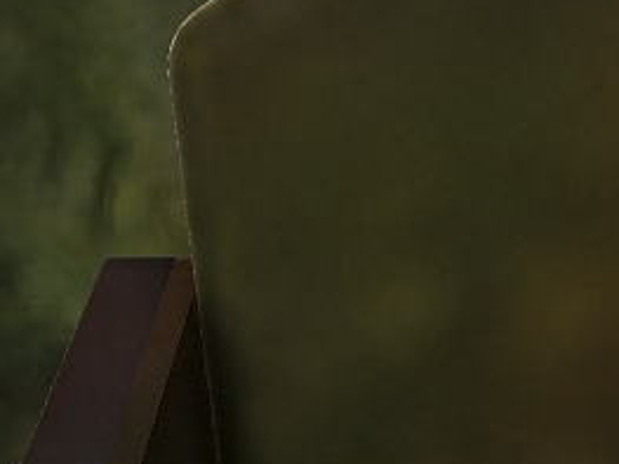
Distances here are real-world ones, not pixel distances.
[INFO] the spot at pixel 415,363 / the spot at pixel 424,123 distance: 1.7 cm
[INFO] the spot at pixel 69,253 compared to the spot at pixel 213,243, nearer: the spot at pixel 213,243
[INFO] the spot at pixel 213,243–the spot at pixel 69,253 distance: 16.5 cm
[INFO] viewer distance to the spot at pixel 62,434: 9.6 cm
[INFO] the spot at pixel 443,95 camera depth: 9.8 cm
